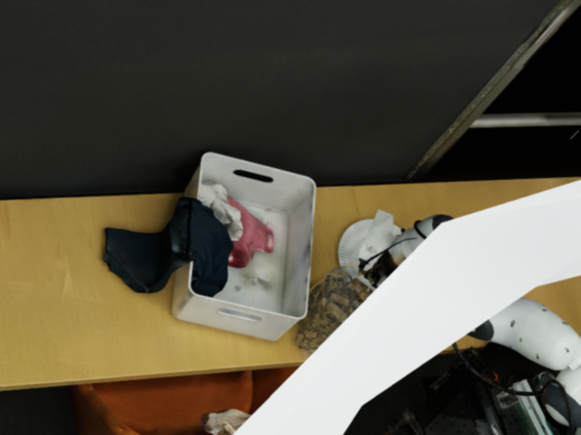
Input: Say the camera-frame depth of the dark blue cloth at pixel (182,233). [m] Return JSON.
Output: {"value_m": 4.42}
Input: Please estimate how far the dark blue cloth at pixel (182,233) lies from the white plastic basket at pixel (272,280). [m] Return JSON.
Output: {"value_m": 0.33}
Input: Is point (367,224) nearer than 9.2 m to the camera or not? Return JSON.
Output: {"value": true}
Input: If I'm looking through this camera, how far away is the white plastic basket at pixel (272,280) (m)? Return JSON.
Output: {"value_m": 4.65}
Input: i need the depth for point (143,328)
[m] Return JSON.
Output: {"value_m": 4.48}
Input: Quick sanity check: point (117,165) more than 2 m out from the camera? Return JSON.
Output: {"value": true}
